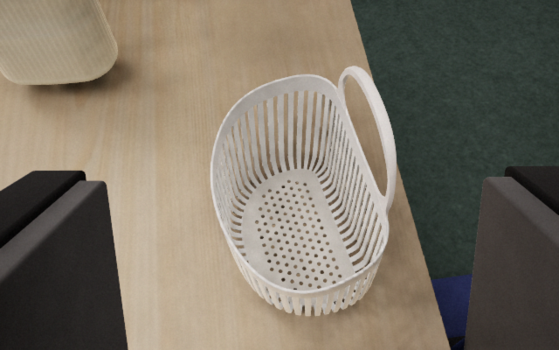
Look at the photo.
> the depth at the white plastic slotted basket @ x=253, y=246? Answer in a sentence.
From where the picture was taken, the white plastic slotted basket @ x=253, y=246 is about 0.378 m away.
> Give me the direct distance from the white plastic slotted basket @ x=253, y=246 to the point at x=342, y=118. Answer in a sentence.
In the real scene, the white plastic slotted basket @ x=253, y=246 and the point at x=342, y=118 are separated by 0.116 m, point to point.
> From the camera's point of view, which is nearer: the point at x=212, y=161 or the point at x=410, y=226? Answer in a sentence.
Of the point at x=410, y=226 and the point at x=212, y=161, the one nearer the lens is the point at x=212, y=161.
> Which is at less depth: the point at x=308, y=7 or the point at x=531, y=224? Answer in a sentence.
In the comparison between the point at x=308, y=7 and the point at x=531, y=224, the closer to the camera is the point at x=531, y=224.
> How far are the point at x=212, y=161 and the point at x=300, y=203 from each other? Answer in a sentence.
The Euclidean distance from the point at x=212, y=161 to the point at x=300, y=203 measures 0.110 m.
